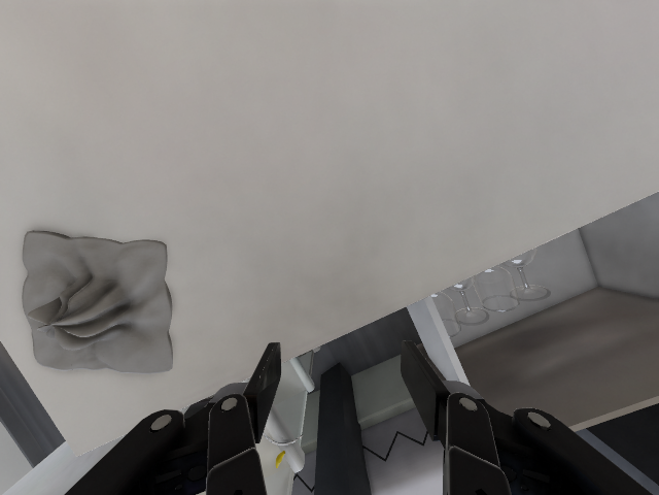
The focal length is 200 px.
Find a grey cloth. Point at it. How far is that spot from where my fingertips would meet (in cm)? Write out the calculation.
Where the fingertips would meet: pixel (340, 349), depth ≈ 12.1 cm
Grey cloth: pixel (73, 290), depth ≈ 17.1 cm
Forward = object depth - fingertip depth = 17.1 - 12.1 = 5.0 cm
Right of the fingertips ≈ -22.8 cm
Down from the fingertips ≈ -2.5 cm
Total distance = √(forward² + right² + down²) = √(5.0² + (-22.8)² + (-2.5)²) = 23.5 cm
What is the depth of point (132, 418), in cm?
20.3
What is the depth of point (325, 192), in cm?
18.2
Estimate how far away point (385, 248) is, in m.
0.186
